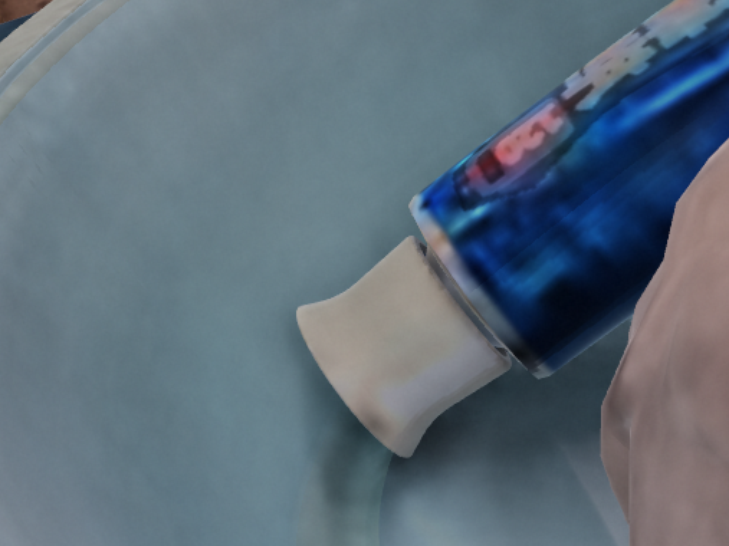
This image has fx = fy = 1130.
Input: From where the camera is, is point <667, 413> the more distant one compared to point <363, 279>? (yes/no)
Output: No.
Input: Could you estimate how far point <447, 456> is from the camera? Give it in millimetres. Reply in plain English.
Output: Depth: 194 millimeters.
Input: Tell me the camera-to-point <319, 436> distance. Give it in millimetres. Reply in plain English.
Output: I'd say 204 millimeters.
